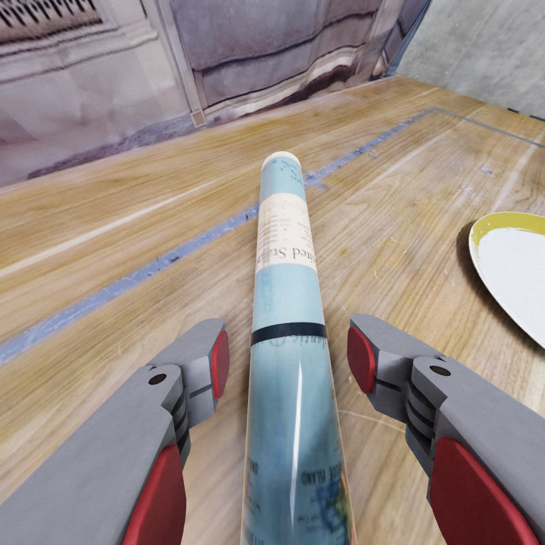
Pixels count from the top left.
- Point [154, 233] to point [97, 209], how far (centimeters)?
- Looks like 10.0 cm.
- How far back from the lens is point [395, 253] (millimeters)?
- 231 mm or so.
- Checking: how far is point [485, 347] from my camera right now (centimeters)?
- Estimated at 17.7 cm.
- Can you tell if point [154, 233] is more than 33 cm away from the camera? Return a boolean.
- False
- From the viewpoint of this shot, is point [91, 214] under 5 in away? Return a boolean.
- False
